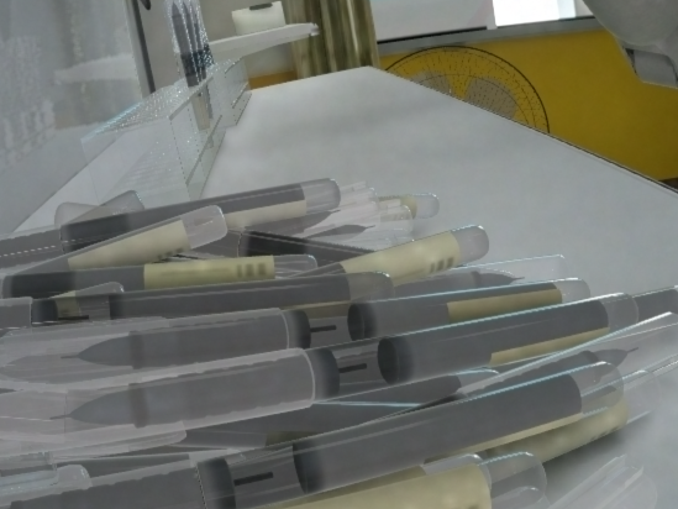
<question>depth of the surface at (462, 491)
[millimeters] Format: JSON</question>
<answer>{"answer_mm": 106}</answer>
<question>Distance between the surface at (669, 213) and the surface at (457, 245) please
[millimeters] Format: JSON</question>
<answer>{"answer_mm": 117}</answer>
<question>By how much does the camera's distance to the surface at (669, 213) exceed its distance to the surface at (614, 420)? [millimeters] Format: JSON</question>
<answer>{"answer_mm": 120}</answer>
